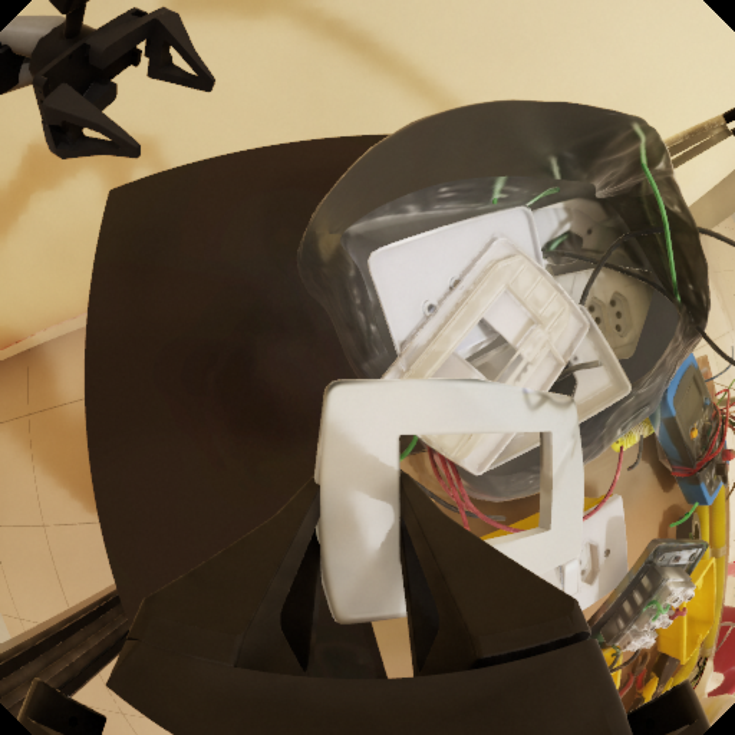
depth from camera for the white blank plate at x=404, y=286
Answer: Roughly 176 mm.
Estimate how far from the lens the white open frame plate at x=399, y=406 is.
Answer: Its depth is about 108 mm.
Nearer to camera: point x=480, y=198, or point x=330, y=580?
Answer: Point x=330, y=580, I think.
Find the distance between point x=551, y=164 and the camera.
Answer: 101 mm from the camera.
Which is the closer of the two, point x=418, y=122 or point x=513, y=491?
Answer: I'd say point x=418, y=122.
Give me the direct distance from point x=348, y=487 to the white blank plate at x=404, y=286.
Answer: I'd say 113 mm.
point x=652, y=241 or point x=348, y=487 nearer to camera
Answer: Point x=348, y=487 sits closer.
